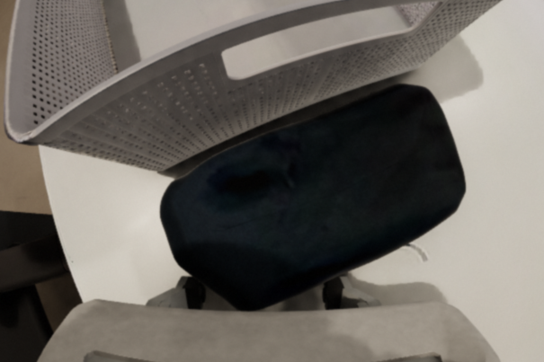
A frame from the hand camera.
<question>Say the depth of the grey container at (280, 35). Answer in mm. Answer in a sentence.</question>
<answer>The photo places the grey container at a depth of 196 millimetres.</answer>
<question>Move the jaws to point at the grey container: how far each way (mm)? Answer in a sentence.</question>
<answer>Along its own axes, the gripper should go toward the grey container by 13 millimetres to the right and 178 millimetres up.</answer>
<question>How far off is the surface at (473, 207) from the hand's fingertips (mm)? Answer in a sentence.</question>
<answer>The surface at (473, 207) lies roughly 188 millimetres from the fingertips.</answer>
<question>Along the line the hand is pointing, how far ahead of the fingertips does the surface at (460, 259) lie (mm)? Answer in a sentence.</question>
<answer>Along where the gripper points, the separation between its tips and the surface at (460, 259) is 16 millimetres.</answer>
